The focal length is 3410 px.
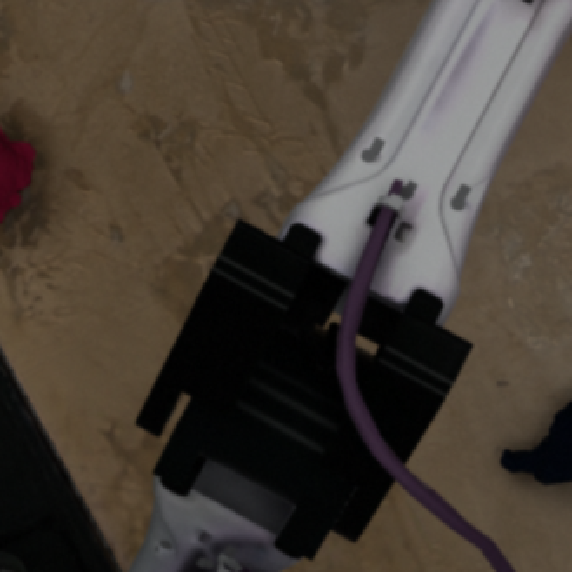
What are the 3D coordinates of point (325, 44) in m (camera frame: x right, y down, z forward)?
(0.018, -0.109, 1.539)

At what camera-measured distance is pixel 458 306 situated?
1540 mm

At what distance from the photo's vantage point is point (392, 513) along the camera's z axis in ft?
5.062

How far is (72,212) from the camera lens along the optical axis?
1.544 m

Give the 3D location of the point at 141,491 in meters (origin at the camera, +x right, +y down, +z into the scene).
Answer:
(-0.065, 0.093, 1.545)

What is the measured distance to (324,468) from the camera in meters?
1.193

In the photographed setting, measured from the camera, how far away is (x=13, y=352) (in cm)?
154.6

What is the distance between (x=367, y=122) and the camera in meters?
1.169

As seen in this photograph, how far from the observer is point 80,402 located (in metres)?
1.545

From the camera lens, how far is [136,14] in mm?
1541

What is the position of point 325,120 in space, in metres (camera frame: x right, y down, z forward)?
(0.018, -0.075, 1.540)

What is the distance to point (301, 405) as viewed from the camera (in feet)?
3.933
